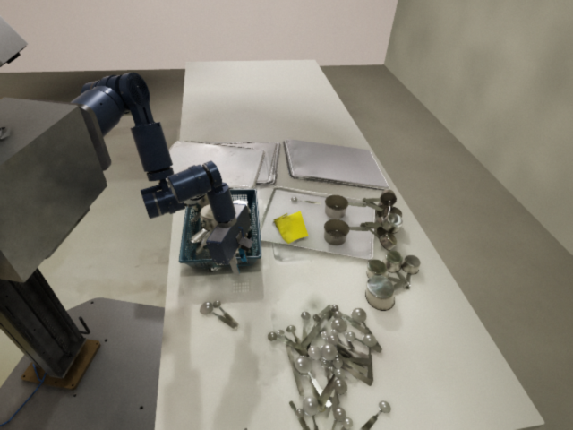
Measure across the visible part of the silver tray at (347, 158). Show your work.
Real span: about 40.6 cm
Edge pixels: (289, 157), (380, 170)
Span in the image = sqrt((380 - 289)^2 + (170 - 157)^2) = 92 px
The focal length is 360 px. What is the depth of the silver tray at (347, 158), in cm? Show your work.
Depth = focal length * real span / span in the image = 360 * 40.6 / 92 = 158.9 cm
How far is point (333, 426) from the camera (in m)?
0.831
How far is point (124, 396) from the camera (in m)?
1.183
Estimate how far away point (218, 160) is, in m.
1.565
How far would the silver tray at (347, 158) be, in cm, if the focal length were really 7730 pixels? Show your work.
Depth = focal length * real span / span in the image = 7730 * 40.6 / 92 = 3411.3 cm
